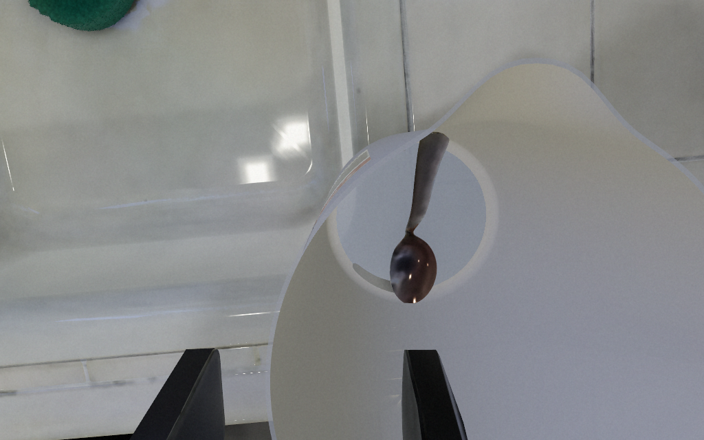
The range from the camera to the metal spoon at (418, 264) is 12.9 in.
The range from the camera to the spot at pixel (667, 46) is 12.2 in.
The range from the camera to the spot at pixel (298, 16) is 19.1 in.
The range from the camera to the spot at pixel (53, 3) is 17.8 in.
The range from the camera to the spot at pixel (60, 115) is 19.9 in.
